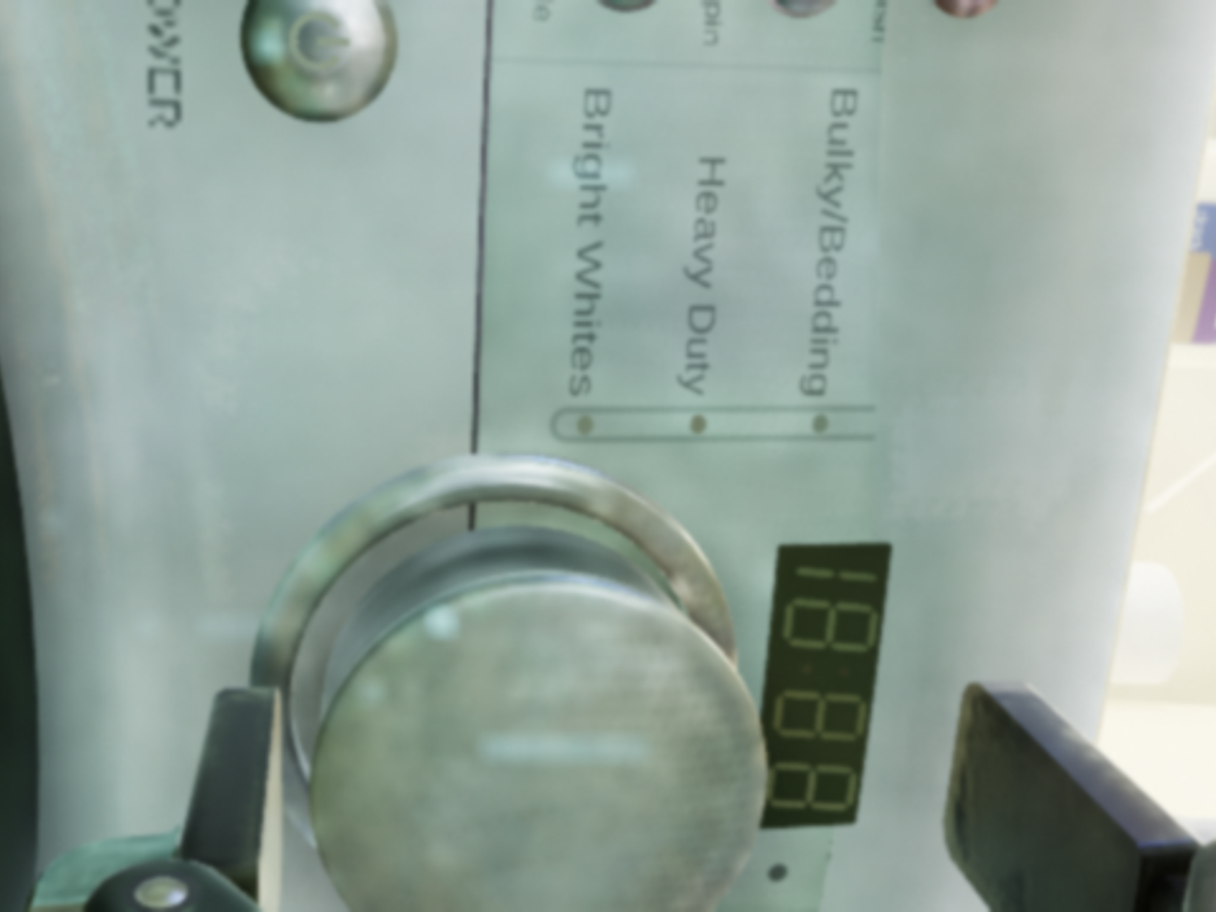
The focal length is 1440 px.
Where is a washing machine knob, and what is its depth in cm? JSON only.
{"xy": [487, 718], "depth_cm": 15.2}
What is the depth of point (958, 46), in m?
0.165
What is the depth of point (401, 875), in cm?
15.8
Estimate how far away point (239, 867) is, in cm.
11.9
